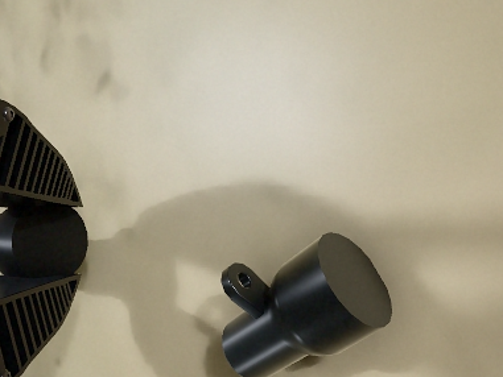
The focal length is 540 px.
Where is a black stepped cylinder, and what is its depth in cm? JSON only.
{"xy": [20, 243], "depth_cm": 16.4}
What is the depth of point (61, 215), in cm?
17.6
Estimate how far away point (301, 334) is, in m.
0.127
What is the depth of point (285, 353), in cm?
13.6
